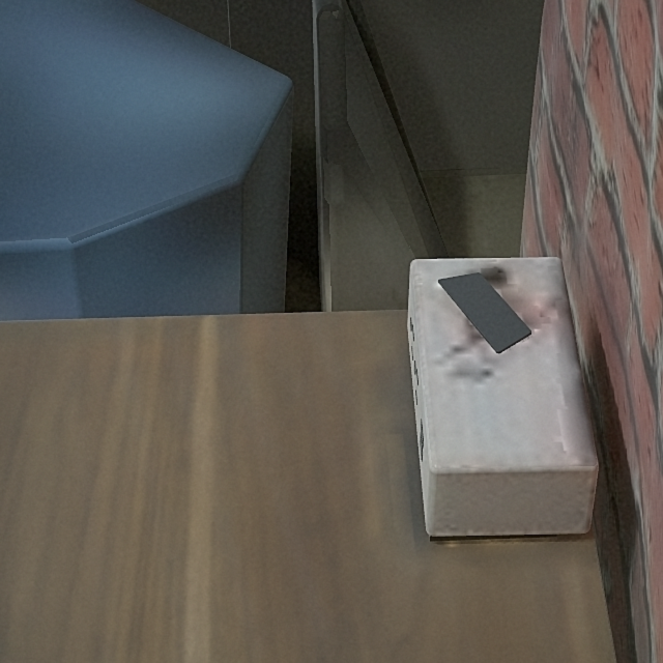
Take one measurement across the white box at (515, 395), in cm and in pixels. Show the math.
True size: about 7.6 cm
Edge pixels: (414, 404), (585, 389)
Size in the image = sqrt((585 - 414)^2 + (404 - 389)^2) = 172 px
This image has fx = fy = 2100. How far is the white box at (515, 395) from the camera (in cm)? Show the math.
Depth = focal length * true size / size in the image = 2100 * 7.6 / 172 = 92.8 cm
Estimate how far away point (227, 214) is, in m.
1.939
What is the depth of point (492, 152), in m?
2.486
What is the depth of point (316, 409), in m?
0.977
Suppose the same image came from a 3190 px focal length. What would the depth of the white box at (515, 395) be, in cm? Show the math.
Depth = focal length * true size / size in the image = 3190 * 7.6 / 172 = 141.0 cm
